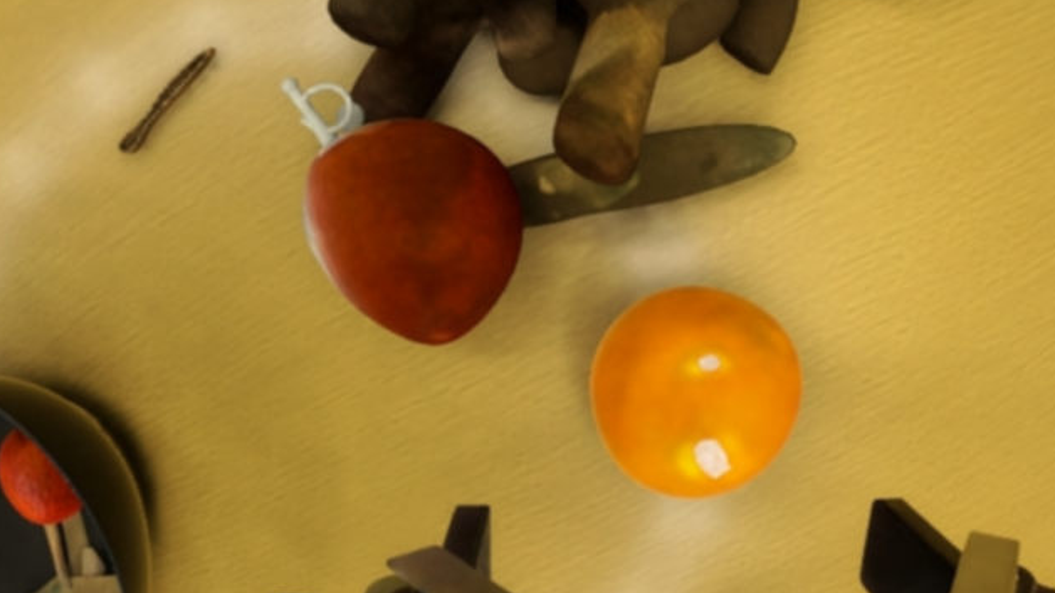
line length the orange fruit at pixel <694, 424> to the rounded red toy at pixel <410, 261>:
10.4 centimeters.
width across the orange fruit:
7.4 centimeters.
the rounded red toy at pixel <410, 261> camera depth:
20.7 centimeters.
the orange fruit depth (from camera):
23.4 centimeters.
